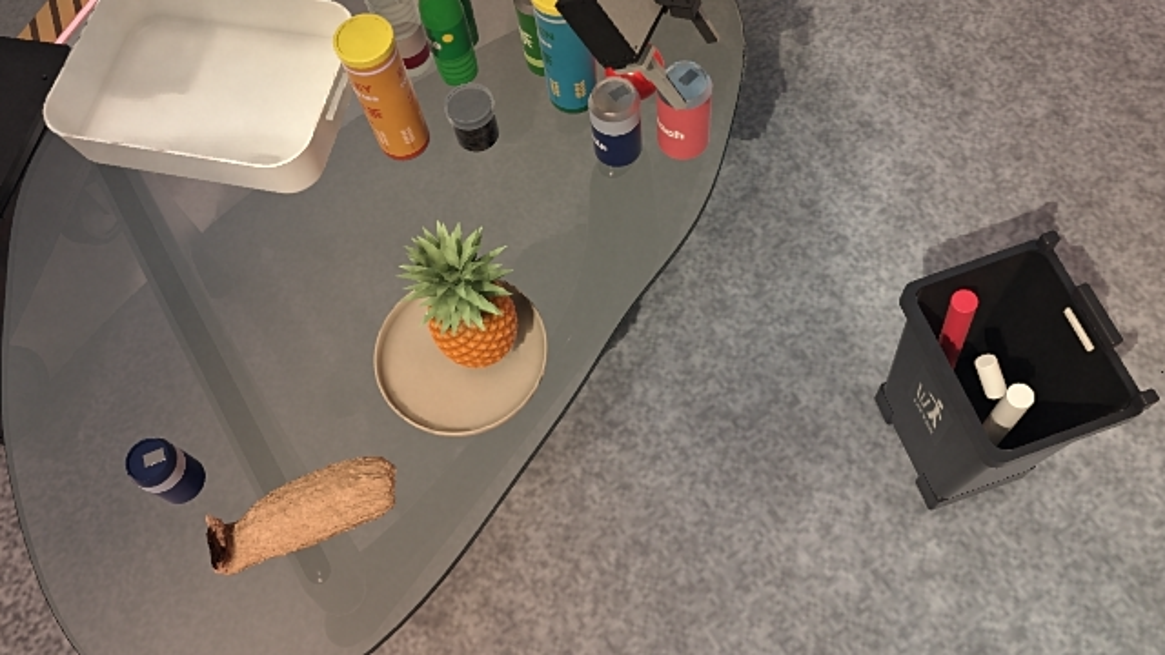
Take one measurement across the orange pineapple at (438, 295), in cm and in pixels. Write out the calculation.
Actual span ≈ 10.6 cm
Opposite edges: (402, 299), (505, 289)
Span in the image = √((505 - 402)² + (299 - 289)²) = 103 px
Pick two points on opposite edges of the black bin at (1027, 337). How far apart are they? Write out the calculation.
Actual span ≈ 24.4 cm
Opposite edges: (950, 267), (1046, 458)
Span in the image = √((1046 - 950)² + (458 - 267)²) = 214 px
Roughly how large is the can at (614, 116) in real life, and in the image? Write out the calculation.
Actual span ≈ 11.5 cm
Opposite edges: (613, 76), (617, 167)
Span in the image = √((617 - 613)² + (167 - 76)²) = 91 px
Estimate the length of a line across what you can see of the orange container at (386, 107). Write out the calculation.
Actual span ≈ 6.5 cm
Opposite edges: (366, 116), (416, 95)
Span in the image = √((416 - 366)² + (116 - 95)²) = 54 px
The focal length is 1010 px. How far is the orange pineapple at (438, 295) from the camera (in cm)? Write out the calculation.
Depth = focal length · actual span / span in the image = 1010 · 10.6 / 103 = 103.9 cm
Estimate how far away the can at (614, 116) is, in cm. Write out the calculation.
Depth = focal length · actual span / span in the image = 1010 · 11.5 / 91 = 127.6 cm
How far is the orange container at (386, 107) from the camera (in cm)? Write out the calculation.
Depth = focal length · actual span / span in the image = 1010 · 6.5 / 54 = 121.6 cm
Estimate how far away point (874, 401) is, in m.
1.510
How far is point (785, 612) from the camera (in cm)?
139.8
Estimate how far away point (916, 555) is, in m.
1.414
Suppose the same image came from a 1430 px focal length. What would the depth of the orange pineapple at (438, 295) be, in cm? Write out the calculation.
Depth = focal length · actual span / span in the image = 1430 · 10.6 / 103 = 147.2 cm
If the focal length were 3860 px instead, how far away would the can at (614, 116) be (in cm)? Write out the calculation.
Depth = focal length · actual span / span in the image = 3860 · 11.5 / 91 = 487.8 cm
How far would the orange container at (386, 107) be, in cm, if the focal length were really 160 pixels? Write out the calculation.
Depth = focal length · actual span / span in the image = 160 · 6.5 / 54 = 19.3 cm
